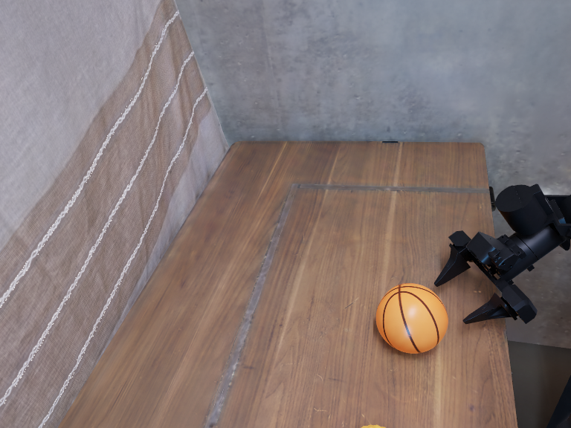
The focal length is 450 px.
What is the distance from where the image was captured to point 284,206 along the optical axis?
1.160 metres

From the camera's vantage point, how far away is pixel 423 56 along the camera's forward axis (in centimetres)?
113.9

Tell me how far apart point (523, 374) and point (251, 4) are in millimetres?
1528

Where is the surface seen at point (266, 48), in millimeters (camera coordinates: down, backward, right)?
(-452, -1239, -52)

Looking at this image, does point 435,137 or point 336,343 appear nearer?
point 336,343

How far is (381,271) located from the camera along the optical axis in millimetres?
945

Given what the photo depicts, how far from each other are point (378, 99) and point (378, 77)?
0.210 ft

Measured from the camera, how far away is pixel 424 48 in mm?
1127

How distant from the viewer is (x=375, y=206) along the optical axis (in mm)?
1107

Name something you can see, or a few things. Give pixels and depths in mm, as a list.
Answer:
- orange basketball (404, 316): 728 mm

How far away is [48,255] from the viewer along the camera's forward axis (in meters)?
0.748

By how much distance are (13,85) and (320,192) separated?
72.3 cm

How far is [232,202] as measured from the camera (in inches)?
47.57

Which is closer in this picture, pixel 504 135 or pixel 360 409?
pixel 360 409

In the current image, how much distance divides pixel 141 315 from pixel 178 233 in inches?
9.93

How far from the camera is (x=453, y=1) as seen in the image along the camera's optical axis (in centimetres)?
104.3

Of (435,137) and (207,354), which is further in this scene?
(435,137)

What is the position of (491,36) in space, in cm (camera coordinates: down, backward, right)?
(-41.8, -106.9, 48.7)
